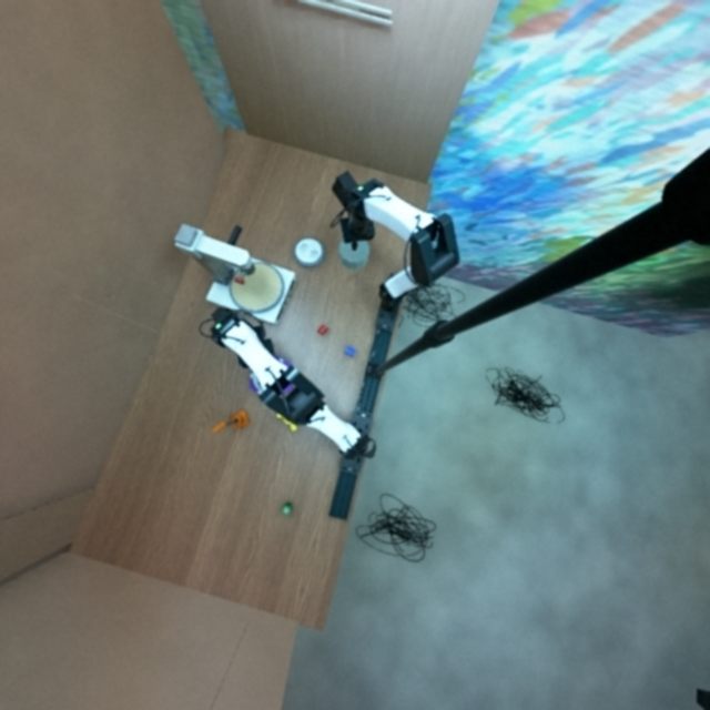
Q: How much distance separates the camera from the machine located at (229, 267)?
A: About 894 mm from the camera.
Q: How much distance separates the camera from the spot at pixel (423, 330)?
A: About 1745 mm from the camera.
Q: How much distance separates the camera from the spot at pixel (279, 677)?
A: About 627 mm from the camera.
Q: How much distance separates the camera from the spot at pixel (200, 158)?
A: About 913 mm from the camera.
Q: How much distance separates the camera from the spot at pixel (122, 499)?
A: About 822 mm from the camera.
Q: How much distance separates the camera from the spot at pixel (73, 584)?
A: About 700 mm from the camera.
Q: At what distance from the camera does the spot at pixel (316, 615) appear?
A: 797 mm or so.
